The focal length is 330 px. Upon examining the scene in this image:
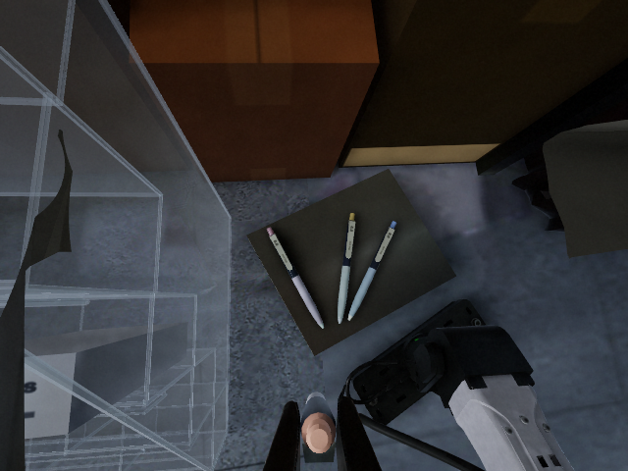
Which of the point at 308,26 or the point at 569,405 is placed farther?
the point at 569,405

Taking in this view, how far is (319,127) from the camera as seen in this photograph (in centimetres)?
34.9

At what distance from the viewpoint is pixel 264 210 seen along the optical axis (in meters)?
0.482

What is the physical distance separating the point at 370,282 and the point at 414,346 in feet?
0.320

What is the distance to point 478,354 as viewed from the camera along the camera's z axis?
0.310m

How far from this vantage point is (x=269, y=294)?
460mm

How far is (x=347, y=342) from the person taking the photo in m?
0.460

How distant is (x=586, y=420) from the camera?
47.5cm

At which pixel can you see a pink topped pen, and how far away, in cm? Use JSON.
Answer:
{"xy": [309, 304], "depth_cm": 41.4}

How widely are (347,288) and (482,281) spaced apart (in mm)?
219

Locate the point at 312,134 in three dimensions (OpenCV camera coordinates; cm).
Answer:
(-0.2, -11.1, 36.4)

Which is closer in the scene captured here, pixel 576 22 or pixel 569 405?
pixel 576 22

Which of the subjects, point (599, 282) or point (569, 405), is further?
point (599, 282)

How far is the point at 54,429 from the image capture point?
0.114m

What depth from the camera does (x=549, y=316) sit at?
0.499m

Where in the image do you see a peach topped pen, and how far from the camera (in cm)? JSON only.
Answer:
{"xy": [321, 447], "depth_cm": 7.7}

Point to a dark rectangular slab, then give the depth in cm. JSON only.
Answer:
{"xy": [311, 235], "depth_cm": 44.2}

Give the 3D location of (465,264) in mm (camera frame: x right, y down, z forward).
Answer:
(229, 44, 500)

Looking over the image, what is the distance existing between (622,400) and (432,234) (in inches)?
14.51

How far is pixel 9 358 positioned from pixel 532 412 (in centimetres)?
35.3
